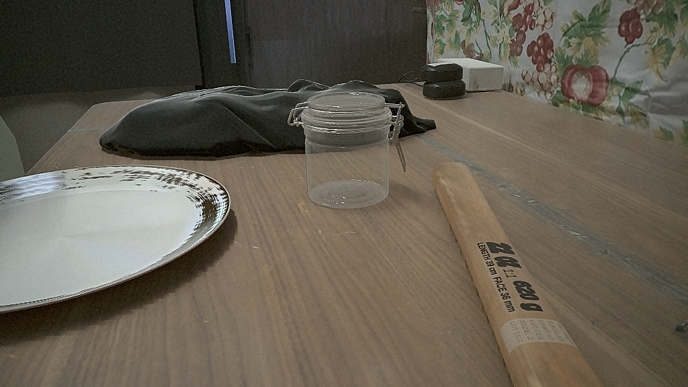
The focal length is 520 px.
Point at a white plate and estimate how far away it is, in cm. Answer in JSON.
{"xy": [107, 242], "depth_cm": 39.3}
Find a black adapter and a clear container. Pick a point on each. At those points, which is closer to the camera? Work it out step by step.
Black adapter: at (447, 93), depth ≈ 88.4 cm
Clear container: at (338, 119), depth ≈ 42.2 cm
Compare the depths: 42.2 < 88.4
Closer to the camera: clear container
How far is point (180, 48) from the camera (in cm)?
191.1
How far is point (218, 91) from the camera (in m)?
0.706
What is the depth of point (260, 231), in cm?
41.2
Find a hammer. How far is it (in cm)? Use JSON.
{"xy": [541, 358], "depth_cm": 22.2}
